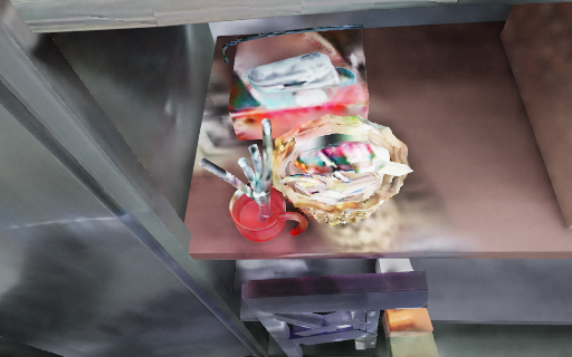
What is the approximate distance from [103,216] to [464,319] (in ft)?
2.158

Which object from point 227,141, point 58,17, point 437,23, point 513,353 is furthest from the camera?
point 513,353

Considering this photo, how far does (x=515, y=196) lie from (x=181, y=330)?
66.8cm

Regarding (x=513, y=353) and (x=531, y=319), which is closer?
(x=531, y=319)

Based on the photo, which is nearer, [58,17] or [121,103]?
[58,17]

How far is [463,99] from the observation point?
0.636 m

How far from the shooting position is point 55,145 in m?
0.338

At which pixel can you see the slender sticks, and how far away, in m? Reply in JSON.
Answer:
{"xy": [260, 192], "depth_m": 0.491}

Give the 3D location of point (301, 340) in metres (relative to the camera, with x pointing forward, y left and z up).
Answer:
(0.785, -0.028, -0.300)

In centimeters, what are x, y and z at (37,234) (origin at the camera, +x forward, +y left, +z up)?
(46.3, 27.1, -6.2)

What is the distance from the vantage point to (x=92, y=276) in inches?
22.72

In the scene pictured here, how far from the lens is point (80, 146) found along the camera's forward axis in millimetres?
347

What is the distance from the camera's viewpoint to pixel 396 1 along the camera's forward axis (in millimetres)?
245

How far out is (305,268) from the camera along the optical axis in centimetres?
86.3

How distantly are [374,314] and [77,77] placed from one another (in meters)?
0.495

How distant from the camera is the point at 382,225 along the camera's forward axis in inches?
21.22

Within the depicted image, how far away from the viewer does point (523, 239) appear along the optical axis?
0.513m

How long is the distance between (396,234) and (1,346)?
135.3cm
